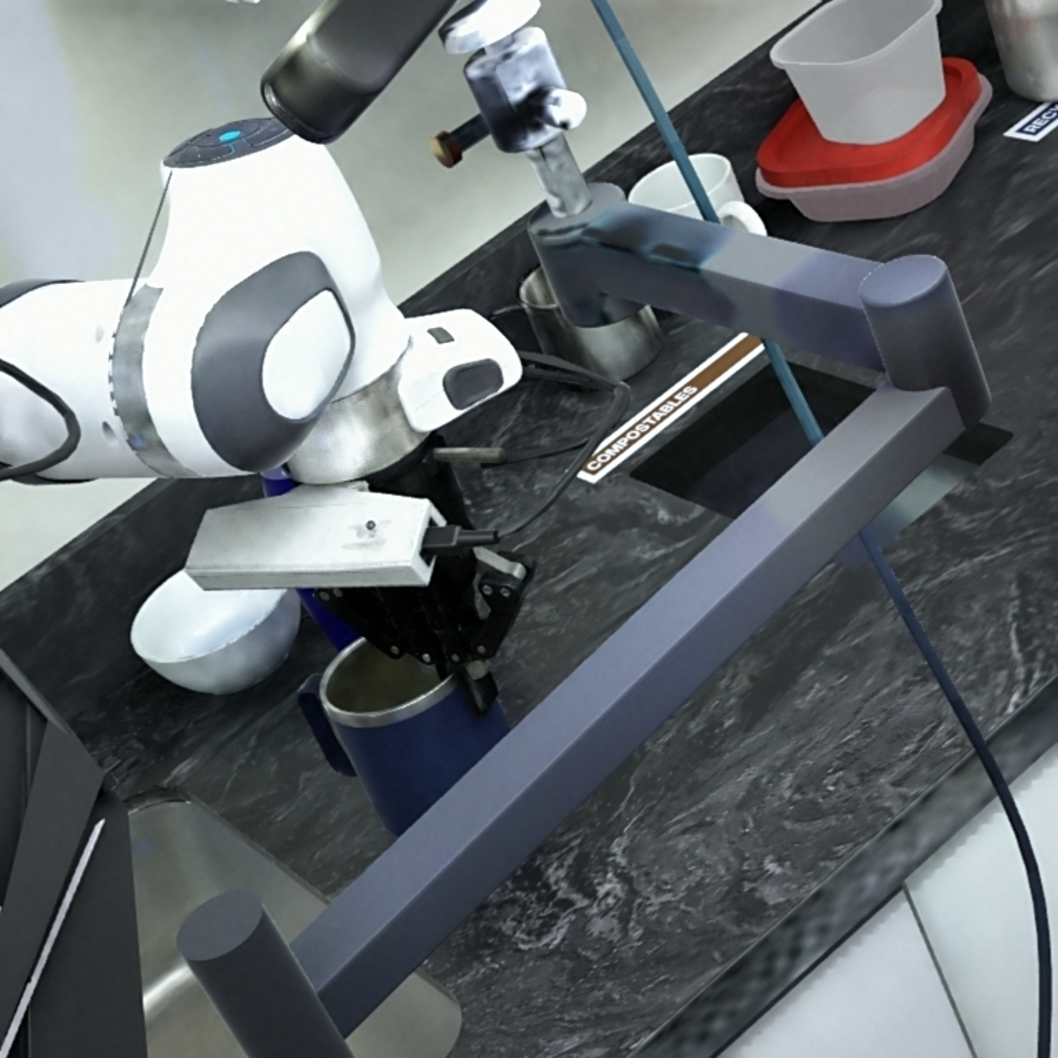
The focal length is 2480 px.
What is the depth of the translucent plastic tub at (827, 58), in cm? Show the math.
Real size ≈ 11.2 cm
Edges: (786, 72), (941, 72)
Size in pixels = 941 − 786 = 155 px
Depth = focal length × real size / size in pixels = 2480 × 11.2 / 155 = 179.2 cm
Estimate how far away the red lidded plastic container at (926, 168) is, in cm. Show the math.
Real size ≈ 16.6 cm
Edges: (756, 181), (976, 121)
Size in pixels = √((976 − 756)² + (181 − 121)²) = 228 px
Depth = focal length × real size / size in pixels = 2480 × 16.6 / 228 = 180.6 cm
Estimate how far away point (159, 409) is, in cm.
112.0
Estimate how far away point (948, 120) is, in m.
1.785
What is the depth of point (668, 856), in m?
1.345
